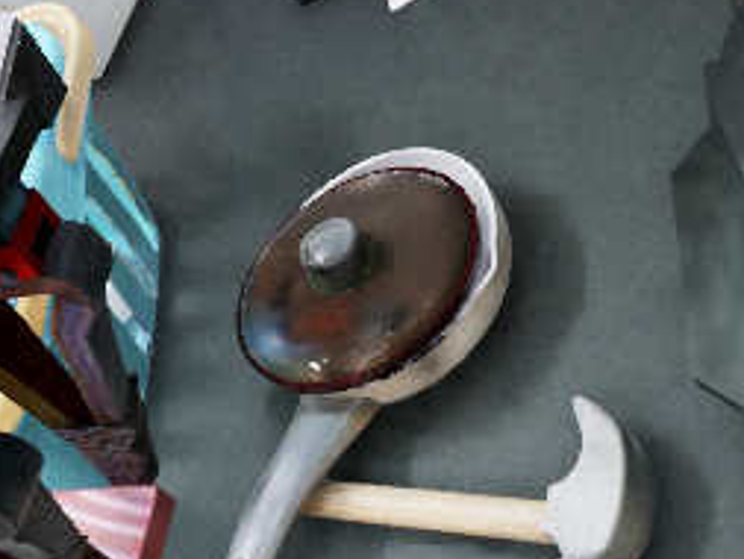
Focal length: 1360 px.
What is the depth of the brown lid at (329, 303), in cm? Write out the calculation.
Physical size ≈ 11.2 cm
Endpoints: (250, 363), (470, 198)
Size in pixels = √((470 − 250)² + (363 − 198)²) = 275 px
Depth = focal length × physical size / size in pixels = 1360 × 11.2 / 275 = 55.4 cm
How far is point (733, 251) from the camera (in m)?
0.46
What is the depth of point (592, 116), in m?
0.58
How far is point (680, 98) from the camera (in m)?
0.56
